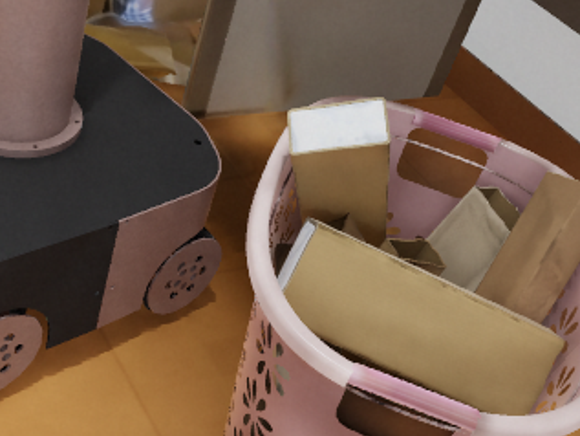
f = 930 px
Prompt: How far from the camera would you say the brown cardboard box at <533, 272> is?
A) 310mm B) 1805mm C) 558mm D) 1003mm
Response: D

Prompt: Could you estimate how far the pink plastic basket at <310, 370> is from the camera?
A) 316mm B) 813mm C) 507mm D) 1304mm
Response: B

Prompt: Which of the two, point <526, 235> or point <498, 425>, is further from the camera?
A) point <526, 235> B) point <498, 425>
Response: A

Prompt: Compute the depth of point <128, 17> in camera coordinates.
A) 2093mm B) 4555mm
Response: A

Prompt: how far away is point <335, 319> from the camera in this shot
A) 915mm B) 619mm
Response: A

